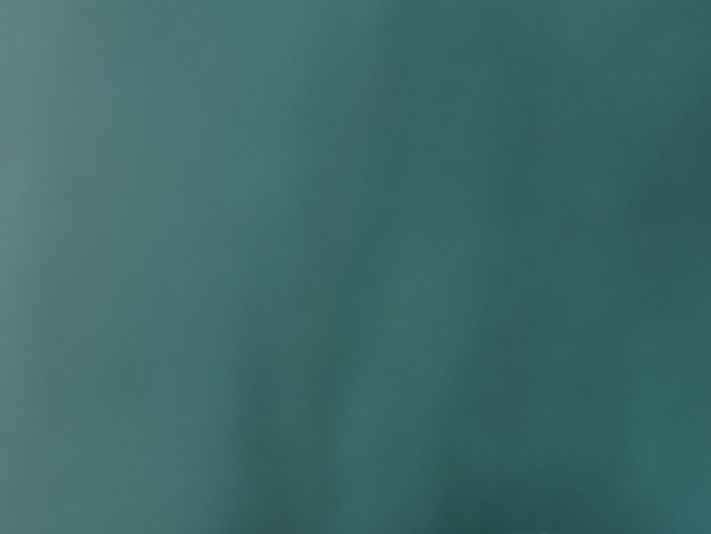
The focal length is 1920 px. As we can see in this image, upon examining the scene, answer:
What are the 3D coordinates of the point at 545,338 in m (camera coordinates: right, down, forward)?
(0.023, 0.009, 0.233)

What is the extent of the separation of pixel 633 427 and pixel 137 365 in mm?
62

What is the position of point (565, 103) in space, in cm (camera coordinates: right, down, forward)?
(2.5, -1.9, 22.7)

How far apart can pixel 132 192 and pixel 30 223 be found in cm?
1.2

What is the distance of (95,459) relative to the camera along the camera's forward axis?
0.224 meters

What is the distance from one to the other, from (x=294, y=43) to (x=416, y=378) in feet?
0.141

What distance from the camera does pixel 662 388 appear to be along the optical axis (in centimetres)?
23.8

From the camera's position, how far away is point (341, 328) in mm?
227

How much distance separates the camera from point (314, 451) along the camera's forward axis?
0.230 m

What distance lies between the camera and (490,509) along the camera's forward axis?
0.236m

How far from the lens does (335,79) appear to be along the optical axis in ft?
0.725

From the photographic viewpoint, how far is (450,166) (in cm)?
22.6

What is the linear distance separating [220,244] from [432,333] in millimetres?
28

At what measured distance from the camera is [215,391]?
0.740ft

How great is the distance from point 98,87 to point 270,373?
0.039 meters

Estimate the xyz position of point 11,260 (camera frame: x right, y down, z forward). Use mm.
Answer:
(-38, -1, 217)

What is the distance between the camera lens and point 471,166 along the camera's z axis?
0.743ft
